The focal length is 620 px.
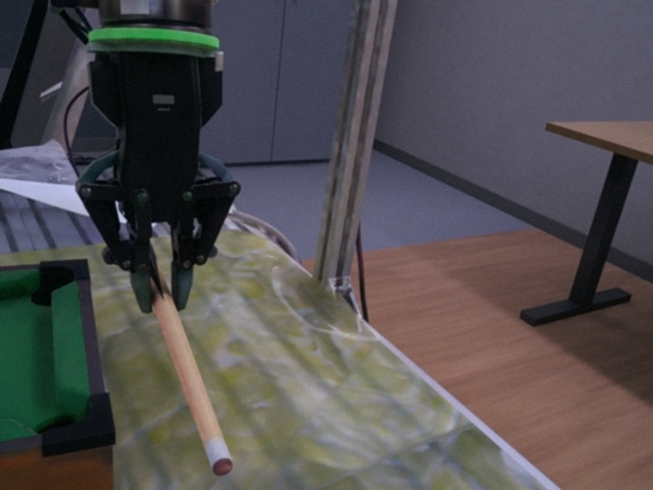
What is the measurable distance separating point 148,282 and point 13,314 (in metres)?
0.114

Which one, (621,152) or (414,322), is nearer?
(621,152)

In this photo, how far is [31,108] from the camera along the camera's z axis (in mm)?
1402

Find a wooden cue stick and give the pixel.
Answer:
(220, 459)

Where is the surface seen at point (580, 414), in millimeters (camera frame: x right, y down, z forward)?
(746, 497, 1818)

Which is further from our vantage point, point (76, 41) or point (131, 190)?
point (76, 41)

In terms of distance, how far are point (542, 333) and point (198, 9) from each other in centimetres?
207.2

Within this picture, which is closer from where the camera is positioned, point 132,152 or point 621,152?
point 132,152

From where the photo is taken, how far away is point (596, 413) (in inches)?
72.09

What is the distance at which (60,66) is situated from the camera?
1.260 m

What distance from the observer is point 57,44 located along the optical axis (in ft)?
4.309

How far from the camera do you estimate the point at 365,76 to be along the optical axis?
1.896 feet

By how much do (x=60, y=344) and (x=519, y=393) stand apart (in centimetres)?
168.5

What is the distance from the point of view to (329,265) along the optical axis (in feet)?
2.135

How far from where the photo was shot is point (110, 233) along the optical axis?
17.71 inches

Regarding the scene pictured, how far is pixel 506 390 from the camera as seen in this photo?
74.26 inches

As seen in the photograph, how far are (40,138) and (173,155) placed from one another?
97.6 cm

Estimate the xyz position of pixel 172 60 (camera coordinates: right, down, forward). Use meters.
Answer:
(-0.108, -0.129, 0.434)
